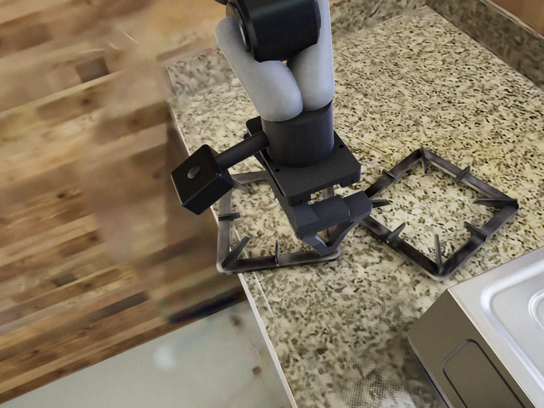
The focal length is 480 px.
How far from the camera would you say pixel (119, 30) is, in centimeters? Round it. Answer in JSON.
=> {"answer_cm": 85}
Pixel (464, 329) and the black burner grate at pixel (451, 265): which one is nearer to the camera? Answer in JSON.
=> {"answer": "pixel (464, 329)"}
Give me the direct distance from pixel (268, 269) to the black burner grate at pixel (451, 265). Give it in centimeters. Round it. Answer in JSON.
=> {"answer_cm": 24}
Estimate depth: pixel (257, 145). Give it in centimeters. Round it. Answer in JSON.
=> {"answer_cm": 38}
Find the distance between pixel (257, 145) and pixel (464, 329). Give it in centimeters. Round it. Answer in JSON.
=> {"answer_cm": 27}
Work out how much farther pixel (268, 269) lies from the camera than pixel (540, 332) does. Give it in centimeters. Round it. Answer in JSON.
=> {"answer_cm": 23}
